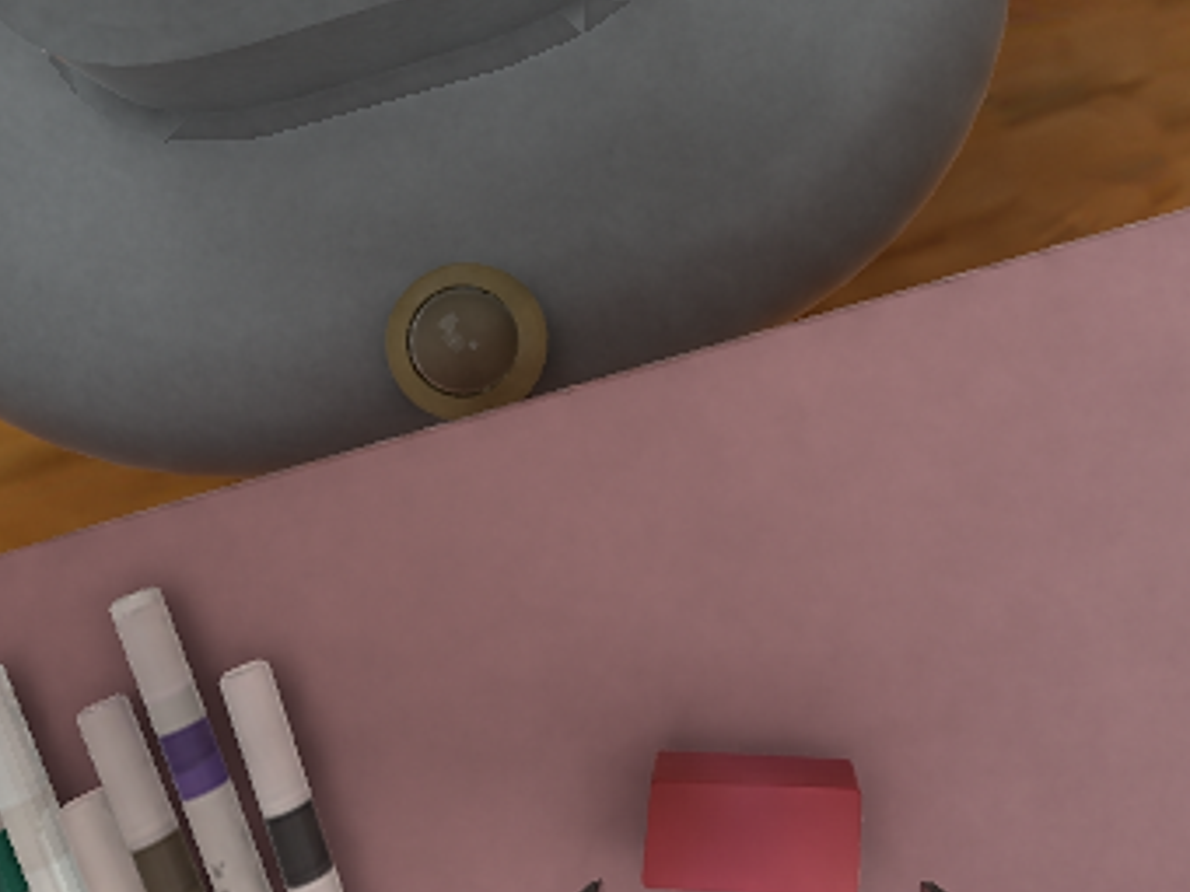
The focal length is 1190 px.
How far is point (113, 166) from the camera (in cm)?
46.5
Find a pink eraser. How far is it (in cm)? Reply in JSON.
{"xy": [799, 802], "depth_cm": 21.7}
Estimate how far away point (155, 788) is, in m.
0.23
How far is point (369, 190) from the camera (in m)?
0.47
